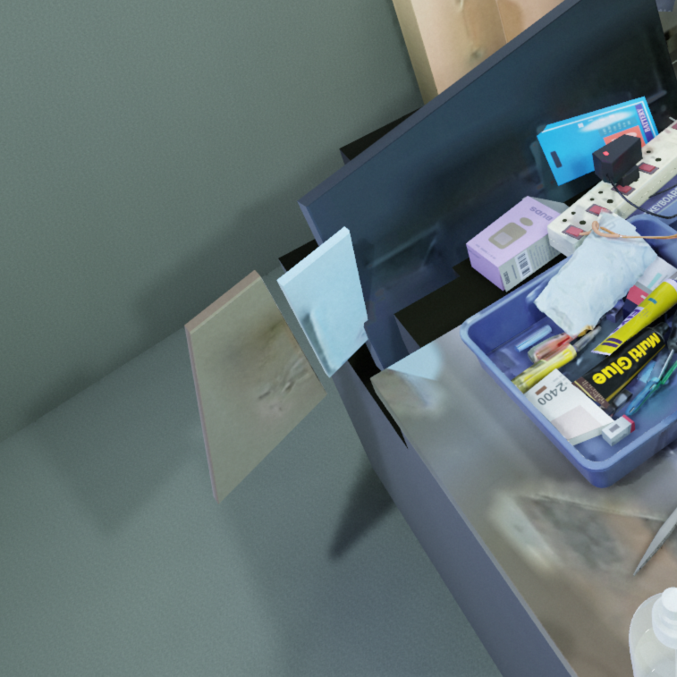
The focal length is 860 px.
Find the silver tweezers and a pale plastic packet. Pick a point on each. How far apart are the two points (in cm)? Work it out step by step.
Silver tweezers: at (669, 522), depth ≈ 83.6 cm
Pale plastic packet: at (602, 279), depth ≈ 104.1 cm
Offset in the image plane ≈ 22.3 cm
Depth offset = 104.1 − 83.6 = 20.5 cm
Straight-line distance = √(offset in the image plane² + depth offset²) = √(22.3² + 20.5²) = 30.3 cm
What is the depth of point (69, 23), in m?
1.876
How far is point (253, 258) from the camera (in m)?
2.451
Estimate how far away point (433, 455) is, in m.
0.962
